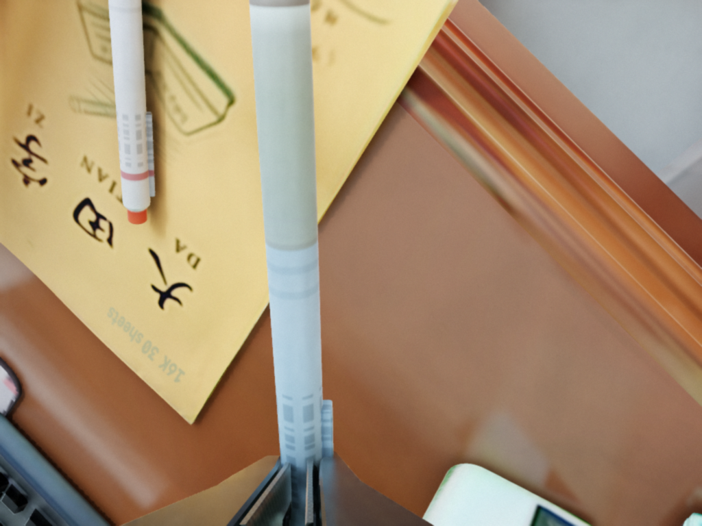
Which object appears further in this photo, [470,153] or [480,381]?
[480,381]

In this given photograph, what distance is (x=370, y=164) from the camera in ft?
0.735

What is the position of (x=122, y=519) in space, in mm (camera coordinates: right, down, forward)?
(-153, 171, 440)

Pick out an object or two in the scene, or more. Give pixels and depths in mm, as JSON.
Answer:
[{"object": "light blue pen", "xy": [285, 162], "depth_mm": 107}, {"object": "white pen", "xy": [134, 105], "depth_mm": 247}]

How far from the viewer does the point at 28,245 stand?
0.344 meters

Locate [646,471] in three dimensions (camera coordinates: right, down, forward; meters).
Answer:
(0.100, 0.071, 0.224)

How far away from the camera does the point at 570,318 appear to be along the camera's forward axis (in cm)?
21.3

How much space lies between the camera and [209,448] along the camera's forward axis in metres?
0.350

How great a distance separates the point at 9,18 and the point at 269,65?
23.0 cm

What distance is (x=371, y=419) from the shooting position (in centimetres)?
27.9

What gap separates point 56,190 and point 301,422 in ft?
0.754

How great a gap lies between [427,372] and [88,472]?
0.949 ft

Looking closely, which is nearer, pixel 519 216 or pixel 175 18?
pixel 519 216

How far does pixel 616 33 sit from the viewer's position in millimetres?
856

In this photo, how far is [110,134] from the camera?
0.277 m

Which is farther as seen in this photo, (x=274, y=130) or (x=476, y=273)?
(x=476, y=273)

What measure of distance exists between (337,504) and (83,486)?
1.326 feet

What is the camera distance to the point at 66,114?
28.5cm
